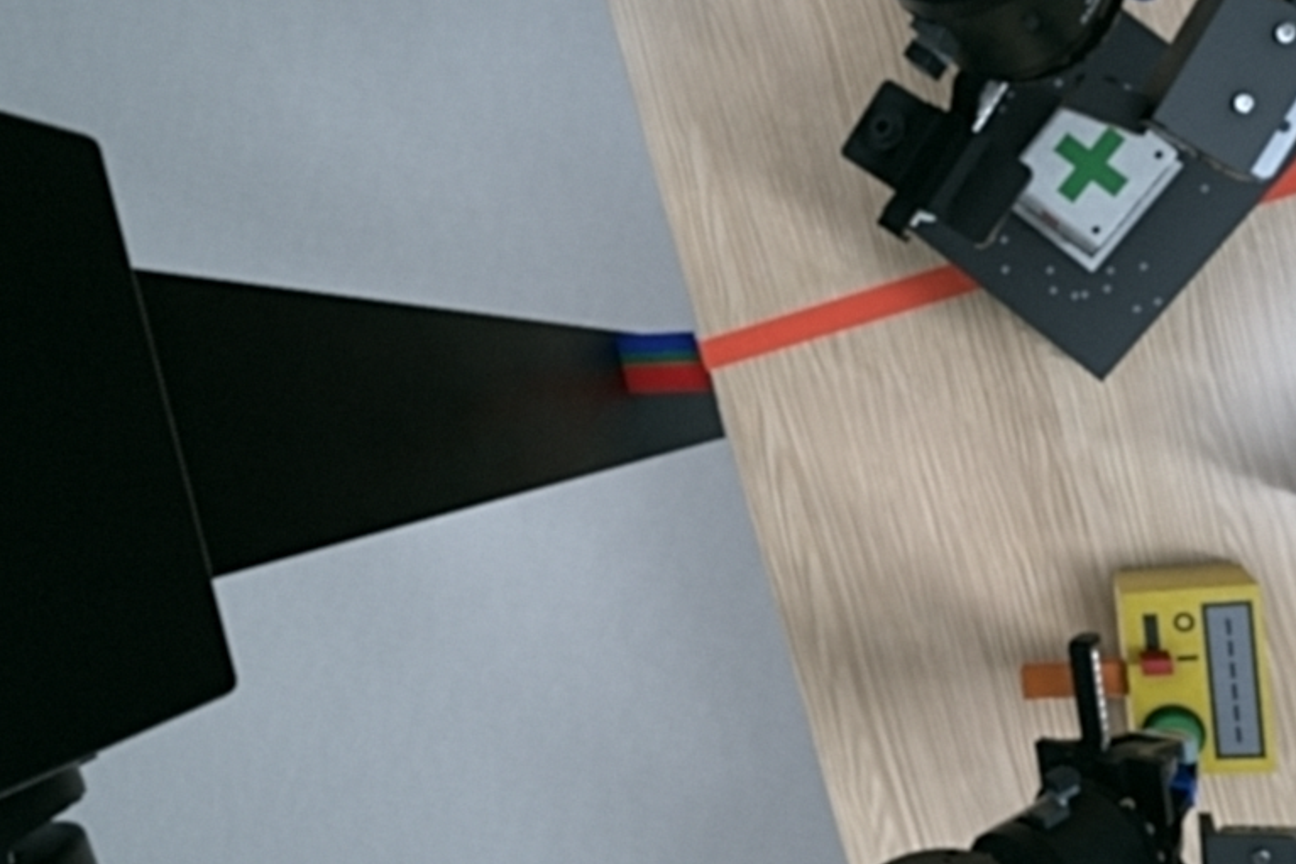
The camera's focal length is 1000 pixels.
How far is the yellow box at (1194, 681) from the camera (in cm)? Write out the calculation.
True size ≈ 11.1 cm
Edges: (1185, 568), (1203, 774)
Size in pixels = √((1203 - 1185)² + (774 - 568)²) = 207 px
Distance = focal length × true size / size in pixels = 1000 × 11.1 / 207 = 53.6 cm
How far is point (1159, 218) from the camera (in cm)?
44.0
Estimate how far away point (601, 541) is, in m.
1.499
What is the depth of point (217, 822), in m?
1.732
